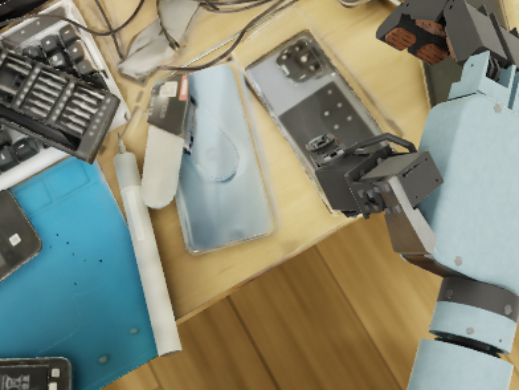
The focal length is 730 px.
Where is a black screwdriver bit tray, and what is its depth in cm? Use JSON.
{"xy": [15, 110], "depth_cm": 64.7}
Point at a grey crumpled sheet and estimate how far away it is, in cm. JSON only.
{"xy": [148, 44], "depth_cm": 66.7}
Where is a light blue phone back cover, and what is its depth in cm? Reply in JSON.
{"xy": [204, 194], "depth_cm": 63.1}
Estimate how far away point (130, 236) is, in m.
0.635
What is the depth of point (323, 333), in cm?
133.7
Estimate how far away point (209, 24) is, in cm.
68.0
